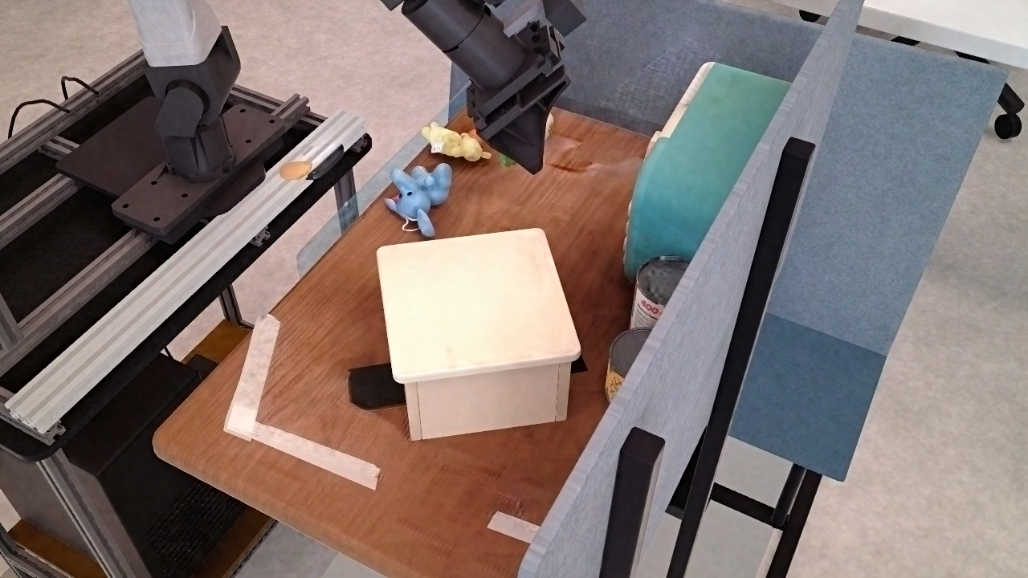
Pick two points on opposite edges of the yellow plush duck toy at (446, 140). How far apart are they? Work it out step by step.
Real size ~ 6.8 cm
Endpoints: (423, 136), (480, 146)
Apparent size = sqrt((480 - 423)**2 + (146 - 136)**2) = 58 px
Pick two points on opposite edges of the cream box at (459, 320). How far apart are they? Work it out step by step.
Real size ~ 16.8 cm
Endpoints: (448, 238), (474, 432)
Apparent size = sqrt((474 - 448)**2 + (432 - 238)**2) = 196 px
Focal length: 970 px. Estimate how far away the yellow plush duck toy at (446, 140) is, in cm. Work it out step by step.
Depth = focal length * real size / apparent size = 970 * 6.8 / 58 = 113.7 cm
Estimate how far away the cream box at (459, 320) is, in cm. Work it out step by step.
Depth = focal length * real size / apparent size = 970 * 16.8 / 196 = 83.1 cm
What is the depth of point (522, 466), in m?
0.80
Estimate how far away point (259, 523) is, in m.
1.31
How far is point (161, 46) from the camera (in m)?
0.87
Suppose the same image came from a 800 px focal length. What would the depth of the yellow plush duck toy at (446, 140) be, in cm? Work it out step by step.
Depth = focal length * real size / apparent size = 800 * 6.8 / 58 = 93.8 cm
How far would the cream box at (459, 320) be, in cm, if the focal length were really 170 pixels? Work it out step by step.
Depth = focal length * real size / apparent size = 170 * 16.8 / 196 = 14.6 cm
